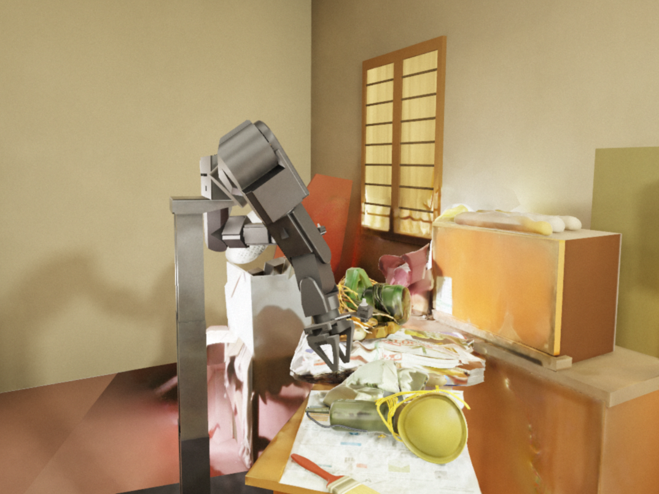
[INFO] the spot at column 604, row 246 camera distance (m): 1.6
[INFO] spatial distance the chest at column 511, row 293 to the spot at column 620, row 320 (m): 0.4
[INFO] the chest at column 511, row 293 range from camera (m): 1.7
